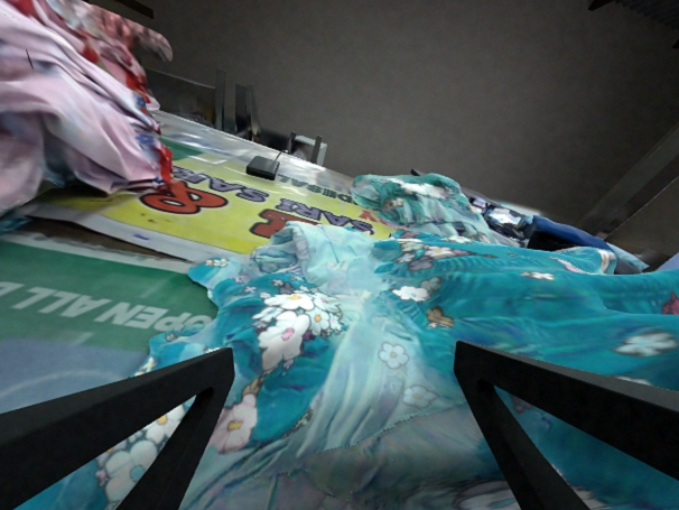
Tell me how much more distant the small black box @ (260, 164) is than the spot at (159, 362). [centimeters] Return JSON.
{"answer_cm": 43}
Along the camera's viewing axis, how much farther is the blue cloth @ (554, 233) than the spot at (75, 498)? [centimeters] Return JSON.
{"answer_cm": 50}
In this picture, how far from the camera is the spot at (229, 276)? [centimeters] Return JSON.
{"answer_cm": 22}
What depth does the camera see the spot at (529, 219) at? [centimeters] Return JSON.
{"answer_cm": 83}
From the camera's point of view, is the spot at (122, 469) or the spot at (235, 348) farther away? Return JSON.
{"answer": "spot at (235, 348)"}
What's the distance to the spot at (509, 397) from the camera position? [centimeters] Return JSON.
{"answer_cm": 8}
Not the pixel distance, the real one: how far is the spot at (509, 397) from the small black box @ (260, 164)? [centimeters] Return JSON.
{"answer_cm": 61}
